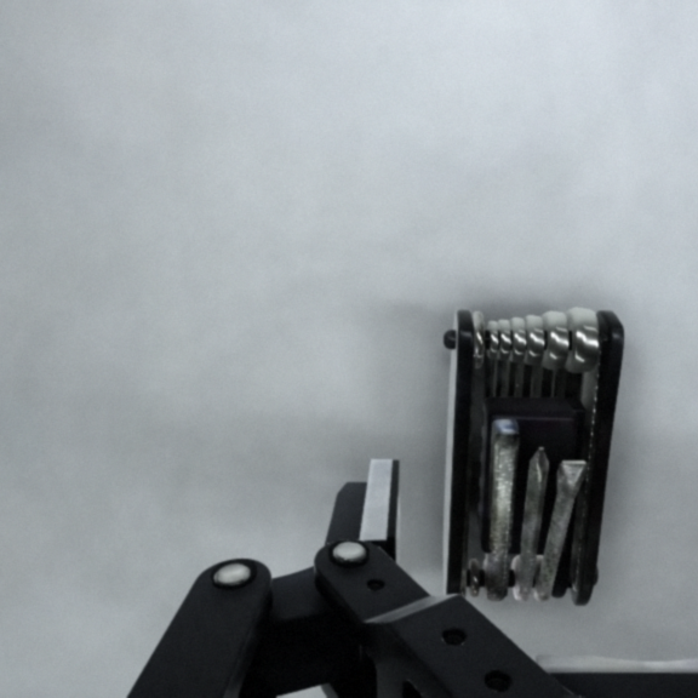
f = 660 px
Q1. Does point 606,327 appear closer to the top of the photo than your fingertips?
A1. Yes.

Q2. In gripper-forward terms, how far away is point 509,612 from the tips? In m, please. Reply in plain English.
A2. Looks like 0.035 metres.

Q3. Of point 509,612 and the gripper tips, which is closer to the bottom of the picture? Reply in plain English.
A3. Point 509,612 is nearer the bottom of the picture than the gripper tips.

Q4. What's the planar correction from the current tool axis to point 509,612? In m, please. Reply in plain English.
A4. You'd go 0.000 metres to the left and 0.063 metres down.

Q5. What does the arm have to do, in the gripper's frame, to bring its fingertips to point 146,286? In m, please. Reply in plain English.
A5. The move is 0.108 metres to the left, 0.045 metres up and 0.035 metres forward.

